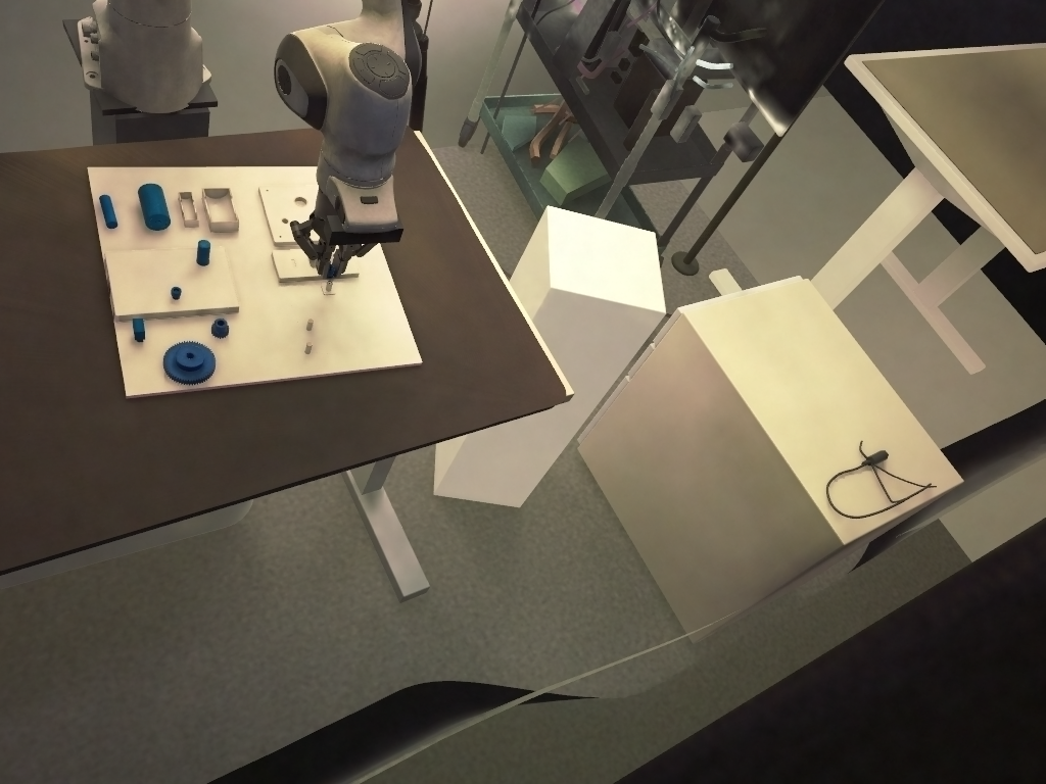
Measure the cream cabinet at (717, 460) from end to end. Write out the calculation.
Actual size ≈ 69.3 cm
Opposite edges: (621, 522), (872, 362)
Size in the image = √((872 − 621)² + (522 − 362)²) = 298 px
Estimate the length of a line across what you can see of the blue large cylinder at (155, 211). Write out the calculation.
Actual size ≈ 6.6 cm
Opposite edges: (148, 183), (160, 230)
Size in the image = √((160 − 148)² + (230 − 183)²) = 49 px
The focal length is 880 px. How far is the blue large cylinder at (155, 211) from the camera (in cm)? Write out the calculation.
Distance from the camera = focal length × actual size ÷ size in the image = 880 × 6.6 ÷ 49 = 118.5 cm
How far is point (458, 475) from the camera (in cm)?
202.0
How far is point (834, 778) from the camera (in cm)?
54.9
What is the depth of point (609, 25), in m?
2.36
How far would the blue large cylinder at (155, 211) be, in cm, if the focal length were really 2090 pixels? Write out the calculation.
Distance from the camera = focal length × actual size ÷ size in the image = 2090 × 6.6 ÷ 49 = 281.5 cm
